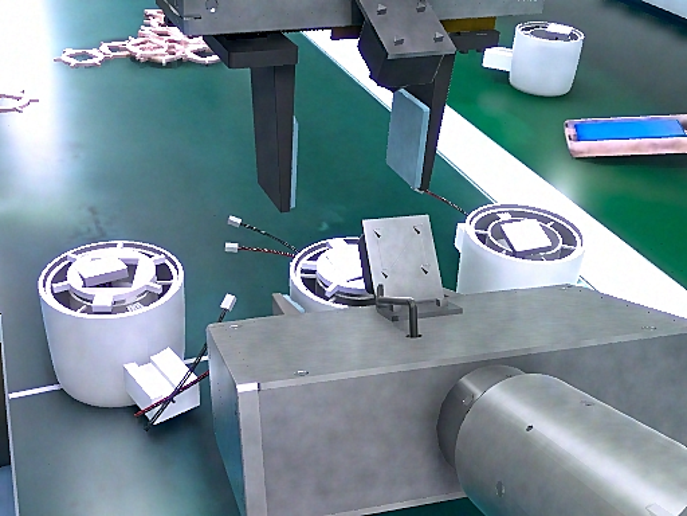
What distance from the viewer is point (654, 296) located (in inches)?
18.73

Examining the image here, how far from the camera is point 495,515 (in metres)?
0.20

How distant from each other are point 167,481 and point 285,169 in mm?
135

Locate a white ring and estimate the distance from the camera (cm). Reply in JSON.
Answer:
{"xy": [140, 285], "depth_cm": 35.4}

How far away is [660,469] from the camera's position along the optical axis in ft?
0.53

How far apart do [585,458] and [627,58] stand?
0.80 m

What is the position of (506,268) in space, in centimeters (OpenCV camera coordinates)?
(7.9, 0.5, 40.1)

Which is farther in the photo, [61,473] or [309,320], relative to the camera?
[61,473]

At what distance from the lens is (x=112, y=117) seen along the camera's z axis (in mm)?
646

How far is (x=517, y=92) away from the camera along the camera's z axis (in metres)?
0.77

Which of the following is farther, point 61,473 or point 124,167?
point 124,167

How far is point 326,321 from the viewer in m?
0.30

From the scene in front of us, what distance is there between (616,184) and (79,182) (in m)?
0.39

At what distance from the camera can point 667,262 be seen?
1.717 feet

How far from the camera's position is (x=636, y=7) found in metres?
1.07

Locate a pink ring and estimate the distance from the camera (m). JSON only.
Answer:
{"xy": [18, 108], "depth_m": 0.641}

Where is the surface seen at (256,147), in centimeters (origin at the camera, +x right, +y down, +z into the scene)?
(-3.7, -4.8, 35.6)

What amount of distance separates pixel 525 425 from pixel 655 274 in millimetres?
332
